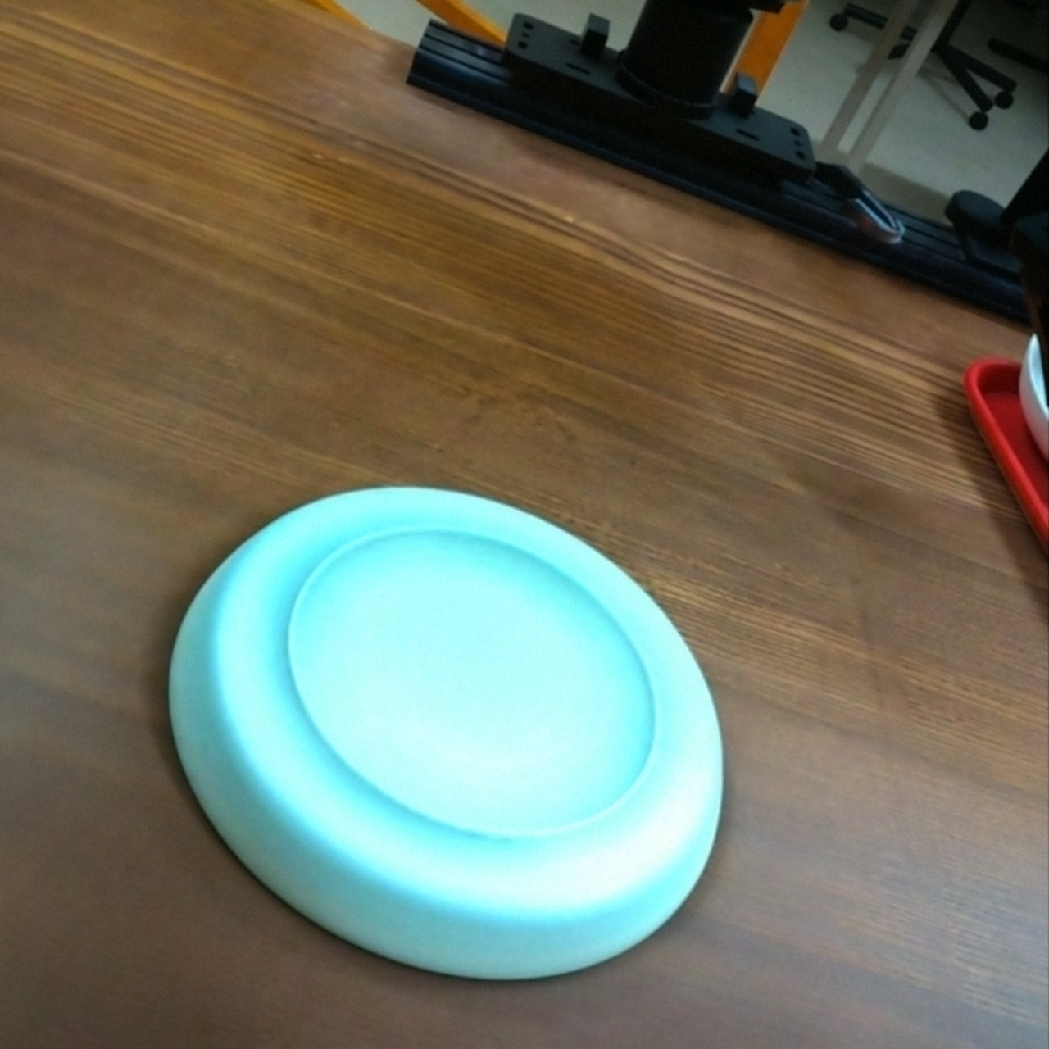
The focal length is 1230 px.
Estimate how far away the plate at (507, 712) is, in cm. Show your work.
True size: about 17.3 cm
Opposite edges: (191, 604), (706, 861)
Apparent size = sqrt((706 - 191)^2 + (861 - 604)^2) = 576 px
Distance from the camera = focal length * true size / apparent size = 1230 * 17.3 / 576 = 36.9 cm
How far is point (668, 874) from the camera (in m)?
0.36
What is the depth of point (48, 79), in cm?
59.2
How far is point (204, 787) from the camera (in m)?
0.34
